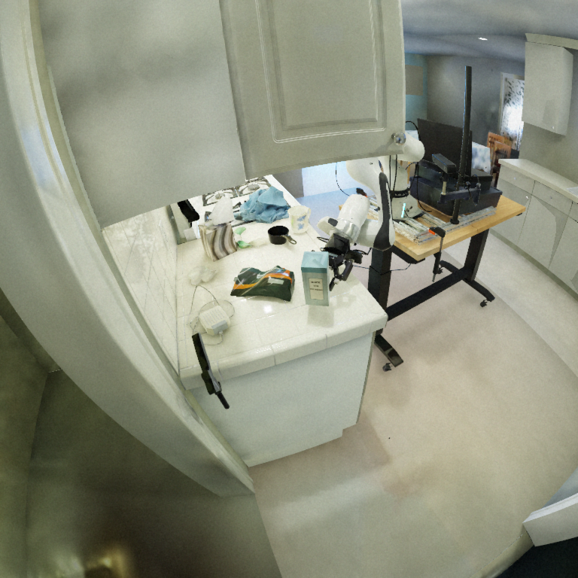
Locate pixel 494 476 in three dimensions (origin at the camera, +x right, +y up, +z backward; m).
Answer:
(1.090, -0.991, -1.046)

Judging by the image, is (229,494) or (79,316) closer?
(79,316)

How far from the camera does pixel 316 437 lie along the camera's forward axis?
130.5cm

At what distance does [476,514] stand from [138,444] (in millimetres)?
1912

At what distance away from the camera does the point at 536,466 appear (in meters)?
0.991

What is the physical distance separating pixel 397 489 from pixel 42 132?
1.729 m

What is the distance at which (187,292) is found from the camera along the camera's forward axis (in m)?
1.016

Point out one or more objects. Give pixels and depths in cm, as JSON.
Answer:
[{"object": "green coffee packet", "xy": [260, 281], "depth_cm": 93.7}, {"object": "white tissue", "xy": [224, 211], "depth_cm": 112.2}, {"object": "striped tissue box", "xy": [226, 245], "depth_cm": 115.0}, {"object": "light blue box", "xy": [313, 265], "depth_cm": 75.3}, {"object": "blue cloth", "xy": [269, 199], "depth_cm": 137.8}]

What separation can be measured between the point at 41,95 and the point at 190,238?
1086mm

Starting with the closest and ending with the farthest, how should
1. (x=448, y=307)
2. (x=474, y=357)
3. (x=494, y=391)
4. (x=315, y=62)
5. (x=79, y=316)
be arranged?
(x=79, y=316) → (x=315, y=62) → (x=494, y=391) → (x=474, y=357) → (x=448, y=307)

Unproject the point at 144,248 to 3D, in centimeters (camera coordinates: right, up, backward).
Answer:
(-40.1, 11.2, -73.9)

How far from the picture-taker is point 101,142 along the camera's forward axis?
0.371 m

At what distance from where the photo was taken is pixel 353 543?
95.5 centimetres

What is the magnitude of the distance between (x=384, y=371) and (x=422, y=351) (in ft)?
1.041

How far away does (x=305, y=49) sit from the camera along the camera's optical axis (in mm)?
390

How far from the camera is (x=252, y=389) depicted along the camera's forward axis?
884 mm

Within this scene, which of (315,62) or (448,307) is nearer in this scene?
(315,62)

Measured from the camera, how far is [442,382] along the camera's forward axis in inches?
61.65
